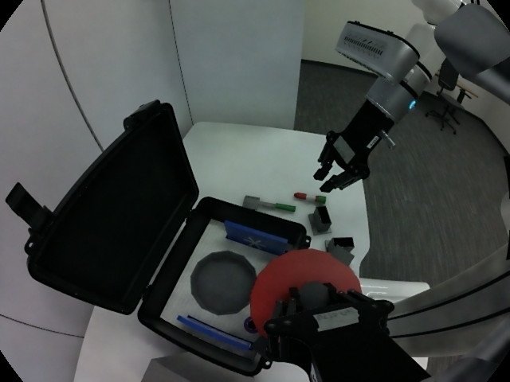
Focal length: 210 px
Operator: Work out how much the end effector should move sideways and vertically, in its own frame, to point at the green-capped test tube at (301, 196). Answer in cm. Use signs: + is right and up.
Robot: [6.1, 11.0]
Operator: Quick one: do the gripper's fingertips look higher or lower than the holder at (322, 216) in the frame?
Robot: lower
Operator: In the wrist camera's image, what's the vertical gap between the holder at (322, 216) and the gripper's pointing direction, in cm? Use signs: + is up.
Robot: 5.8
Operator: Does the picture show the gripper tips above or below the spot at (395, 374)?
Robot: above
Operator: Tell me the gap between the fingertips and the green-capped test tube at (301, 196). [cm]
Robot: 36.2
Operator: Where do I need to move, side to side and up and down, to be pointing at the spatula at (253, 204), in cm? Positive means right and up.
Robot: [-6.3, 9.0]
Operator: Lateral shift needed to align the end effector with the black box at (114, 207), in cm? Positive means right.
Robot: -24.4
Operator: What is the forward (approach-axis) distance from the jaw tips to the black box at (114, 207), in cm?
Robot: 5.2
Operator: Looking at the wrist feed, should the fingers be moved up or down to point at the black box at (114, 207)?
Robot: up
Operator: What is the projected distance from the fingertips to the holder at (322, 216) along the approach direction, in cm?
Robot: 31.0
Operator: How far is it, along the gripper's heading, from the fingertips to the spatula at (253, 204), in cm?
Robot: 32.8
